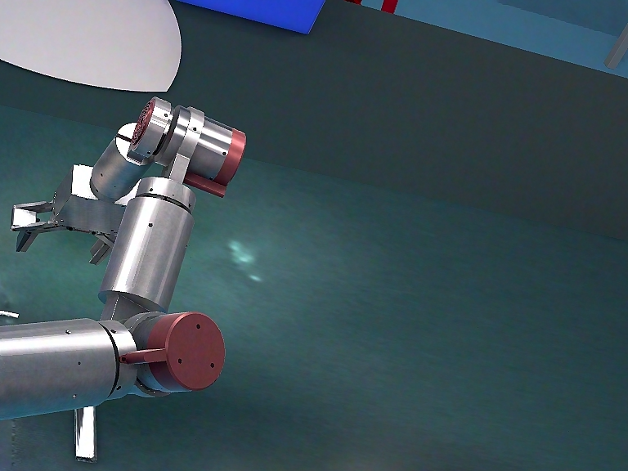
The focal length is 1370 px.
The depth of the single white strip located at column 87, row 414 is 181 cm.
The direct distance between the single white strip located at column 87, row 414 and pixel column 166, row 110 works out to 54 cm.
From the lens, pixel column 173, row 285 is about 139 cm away.
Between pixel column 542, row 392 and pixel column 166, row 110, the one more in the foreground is pixel column 166, row 110.
